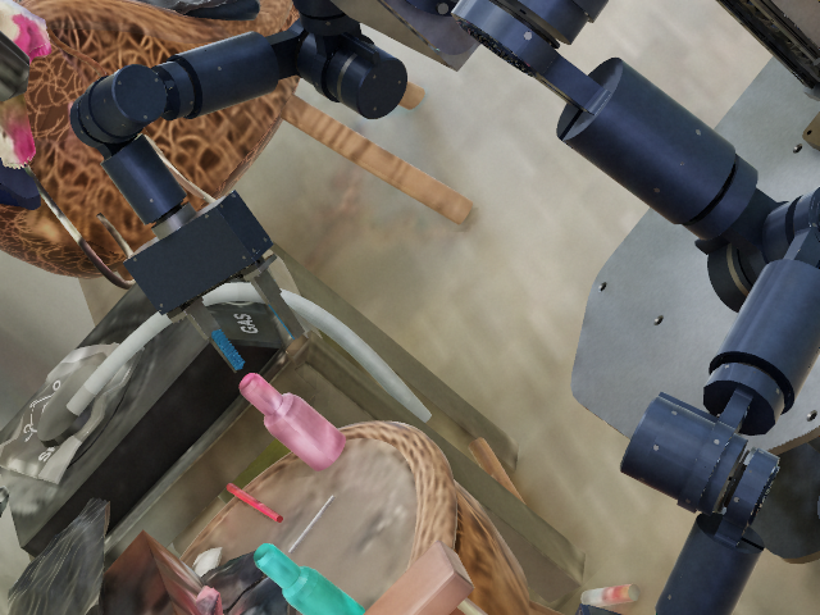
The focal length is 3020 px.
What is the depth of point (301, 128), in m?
4.389
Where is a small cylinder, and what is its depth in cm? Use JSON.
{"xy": [602, 598], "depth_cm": 357.6}
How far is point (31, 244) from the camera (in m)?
4.364
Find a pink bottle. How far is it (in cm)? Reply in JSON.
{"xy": [287, 410], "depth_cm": 328.1}
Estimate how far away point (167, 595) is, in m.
3.131
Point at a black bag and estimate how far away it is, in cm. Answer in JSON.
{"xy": [62, 583], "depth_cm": 311.4}
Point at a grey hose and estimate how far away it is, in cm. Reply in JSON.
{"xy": [324, 326], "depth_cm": 355.1}
